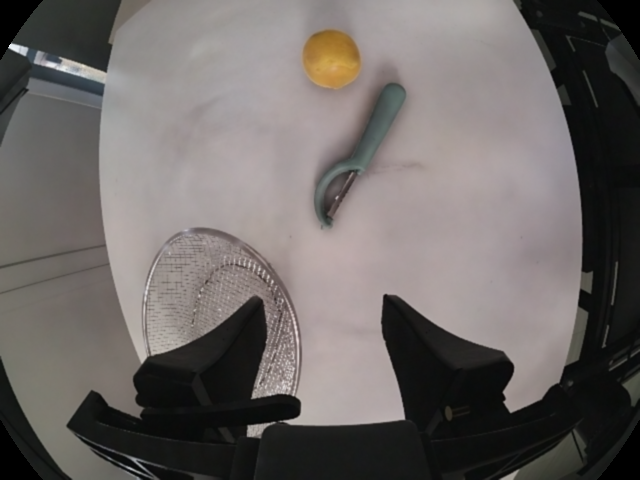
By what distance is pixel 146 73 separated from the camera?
296 millimetres

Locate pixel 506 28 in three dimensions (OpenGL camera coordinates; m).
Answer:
(0.229, 0.260, -0.170)

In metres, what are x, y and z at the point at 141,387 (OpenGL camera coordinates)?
(-0.049, -0.041, -0.049)

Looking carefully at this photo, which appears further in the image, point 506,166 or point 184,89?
point 184,89

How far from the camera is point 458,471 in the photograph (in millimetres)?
28

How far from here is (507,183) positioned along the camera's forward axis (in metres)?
0.21

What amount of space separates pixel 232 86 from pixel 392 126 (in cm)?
20.1

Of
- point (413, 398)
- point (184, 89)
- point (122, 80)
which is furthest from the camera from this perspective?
point (122, 80)

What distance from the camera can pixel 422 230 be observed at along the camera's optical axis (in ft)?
0.77

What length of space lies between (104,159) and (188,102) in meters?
0.24

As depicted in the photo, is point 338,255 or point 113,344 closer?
point 338,255

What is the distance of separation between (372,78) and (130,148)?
0.38 meters

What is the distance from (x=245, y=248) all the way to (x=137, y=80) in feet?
1.32

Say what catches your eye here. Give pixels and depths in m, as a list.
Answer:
- yellow lemon (330, 54): 0.179 m
- silver wire mesh basket (294, 322): 0.206 m
- green peeler (382, 120): 0.212 m

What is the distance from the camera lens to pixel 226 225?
0.941ft

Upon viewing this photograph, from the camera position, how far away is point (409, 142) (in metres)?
0.23

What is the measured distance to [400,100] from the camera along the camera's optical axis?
0.678ft

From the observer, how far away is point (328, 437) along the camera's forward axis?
26 mm
